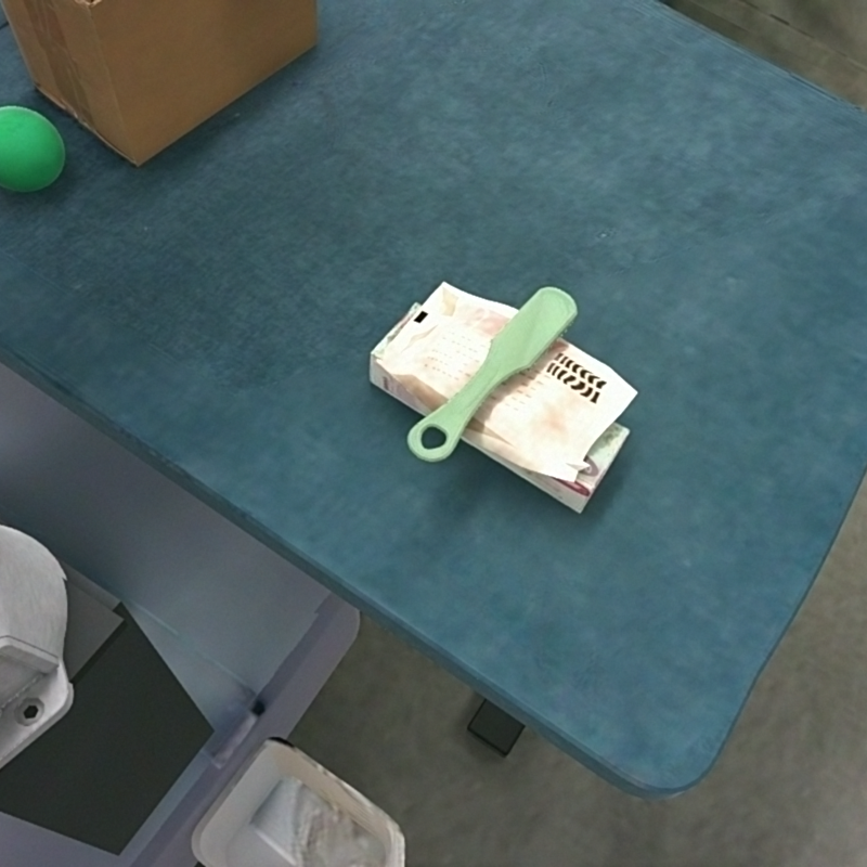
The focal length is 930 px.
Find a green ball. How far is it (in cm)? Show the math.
Position in the image: (15, 149)
Edge pixels: (0, 185), (36, 112)
Size in pixels = sqrt((36 - 0)^2 + (185 - 112)^2) = 81 px
True size: about 6.3 cm
Distance from the camera = focal length * true size / size in pixels = 930 * 6.3 / 81 = 72.3 cm
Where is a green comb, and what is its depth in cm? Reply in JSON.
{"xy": [553, 319], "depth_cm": 66.1}
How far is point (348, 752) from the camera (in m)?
1.298
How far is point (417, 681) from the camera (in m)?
1.359
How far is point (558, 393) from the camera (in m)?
0.657
